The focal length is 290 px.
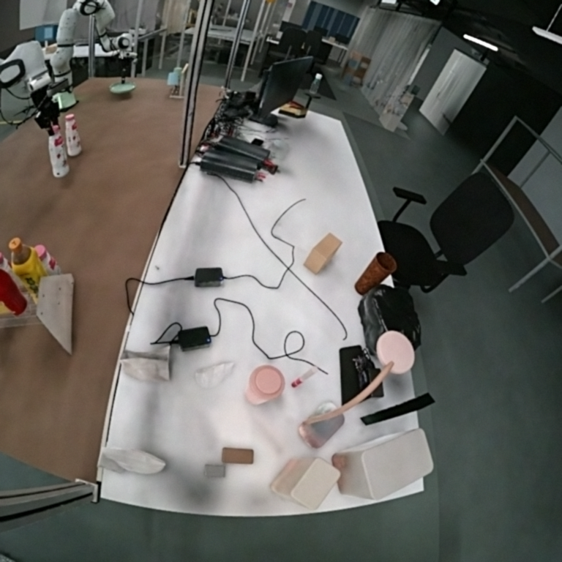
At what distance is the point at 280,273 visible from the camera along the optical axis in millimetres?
965

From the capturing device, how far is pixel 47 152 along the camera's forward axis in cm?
96.5

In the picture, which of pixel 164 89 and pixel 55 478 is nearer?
pixel 55 478

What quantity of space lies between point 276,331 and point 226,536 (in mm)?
1058

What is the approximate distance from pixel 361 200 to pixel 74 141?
1.418 metres

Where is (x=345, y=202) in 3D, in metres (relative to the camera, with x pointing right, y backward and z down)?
(0.313, -1.328, -0.380)

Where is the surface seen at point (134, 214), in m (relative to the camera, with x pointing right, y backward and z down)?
(-0.524, -0.916, -0.239)

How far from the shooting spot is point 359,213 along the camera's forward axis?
131.1cm

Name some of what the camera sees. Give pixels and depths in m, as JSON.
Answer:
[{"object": "desk lamp", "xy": [394, 350], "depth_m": 0.510}, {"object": "screen", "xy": [287, 83], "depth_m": 1.443}, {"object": "pale storage box", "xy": [412, 462], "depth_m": 0.548}, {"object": "brown container", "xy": [385, 268], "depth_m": 0.957}]

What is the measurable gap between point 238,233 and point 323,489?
0.835 m

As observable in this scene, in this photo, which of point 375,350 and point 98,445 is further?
point 375,350

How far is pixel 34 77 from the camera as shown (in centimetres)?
48.9

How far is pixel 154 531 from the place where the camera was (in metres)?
0.853

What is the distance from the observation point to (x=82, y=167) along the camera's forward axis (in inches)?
38.28

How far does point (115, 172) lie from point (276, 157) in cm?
78.3

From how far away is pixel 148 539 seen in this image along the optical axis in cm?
81.9

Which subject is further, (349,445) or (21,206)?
(21,206)

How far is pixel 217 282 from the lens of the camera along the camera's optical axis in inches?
33.07
